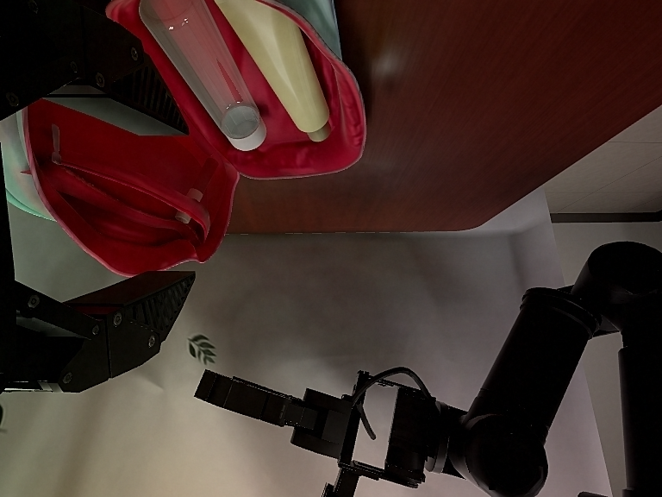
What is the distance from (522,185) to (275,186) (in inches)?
13.96

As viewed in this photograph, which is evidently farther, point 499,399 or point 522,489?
point 499,399

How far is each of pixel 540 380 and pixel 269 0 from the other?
0.414 m

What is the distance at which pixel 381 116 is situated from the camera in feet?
1.085

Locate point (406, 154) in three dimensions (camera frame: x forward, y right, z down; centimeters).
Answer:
(39.9, 8.8, -11.0)

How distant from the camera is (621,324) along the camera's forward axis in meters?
0.393

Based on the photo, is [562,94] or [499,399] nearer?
[562,94]

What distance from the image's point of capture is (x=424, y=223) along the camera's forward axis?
2.079ft

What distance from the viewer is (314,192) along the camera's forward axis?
0.490 metres

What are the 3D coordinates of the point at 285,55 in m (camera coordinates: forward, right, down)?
(0.235, -0.031, -0.133)

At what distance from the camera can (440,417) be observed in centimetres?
37.2

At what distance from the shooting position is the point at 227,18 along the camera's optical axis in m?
0.218

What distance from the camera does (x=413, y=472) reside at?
0.356 m

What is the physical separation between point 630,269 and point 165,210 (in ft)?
1.610

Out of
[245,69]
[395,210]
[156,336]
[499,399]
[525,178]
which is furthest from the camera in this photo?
[395,210]

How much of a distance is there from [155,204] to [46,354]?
220 millimetres

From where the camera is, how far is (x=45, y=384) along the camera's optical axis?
100 mm
